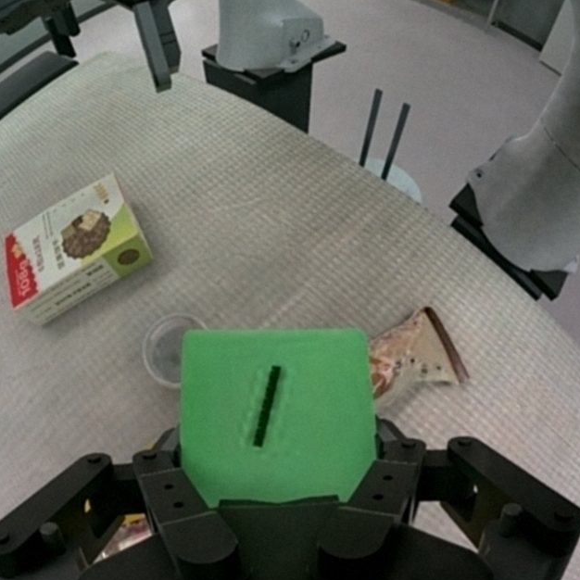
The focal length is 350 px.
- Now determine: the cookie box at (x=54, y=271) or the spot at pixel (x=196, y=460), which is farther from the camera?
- the cookie box at (x=54, y=271)
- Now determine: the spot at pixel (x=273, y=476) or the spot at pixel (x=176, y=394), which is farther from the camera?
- the spot at pixel (x=176, y=394)
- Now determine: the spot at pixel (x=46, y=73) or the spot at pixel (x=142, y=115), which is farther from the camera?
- the spot at pixel (x=46, y=73)
